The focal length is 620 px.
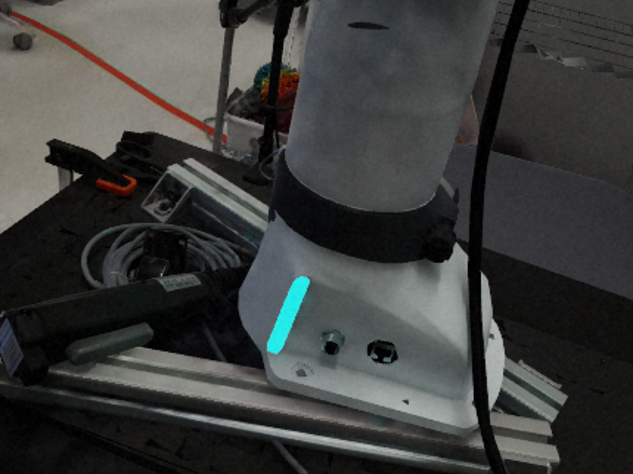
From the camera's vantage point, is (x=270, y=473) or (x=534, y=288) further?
(x=534, y=288)

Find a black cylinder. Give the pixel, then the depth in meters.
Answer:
(16, 338), 0.408 meters

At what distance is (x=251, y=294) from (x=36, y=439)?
0.619ft

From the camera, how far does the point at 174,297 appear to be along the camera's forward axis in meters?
0.499

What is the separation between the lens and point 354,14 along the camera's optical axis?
0.380m

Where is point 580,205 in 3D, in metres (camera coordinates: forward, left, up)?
(1.367, -0.577, 0.068)

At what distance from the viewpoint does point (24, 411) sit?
0.468 meters

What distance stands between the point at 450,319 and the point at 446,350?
0.071 feet

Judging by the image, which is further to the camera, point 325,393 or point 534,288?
point 534,288

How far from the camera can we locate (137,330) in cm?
47.0

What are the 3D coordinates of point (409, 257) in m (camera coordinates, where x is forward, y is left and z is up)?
(0.419, -0.062, -0.014)

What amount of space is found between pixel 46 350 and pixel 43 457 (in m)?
0.086

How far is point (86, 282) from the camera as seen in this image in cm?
57.8

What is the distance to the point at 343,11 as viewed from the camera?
1.256ft

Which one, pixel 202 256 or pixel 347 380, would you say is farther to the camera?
pixel 202 256

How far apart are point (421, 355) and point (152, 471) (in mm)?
213

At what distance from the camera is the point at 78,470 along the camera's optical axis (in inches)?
17.56

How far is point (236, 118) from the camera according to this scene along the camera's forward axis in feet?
6.046
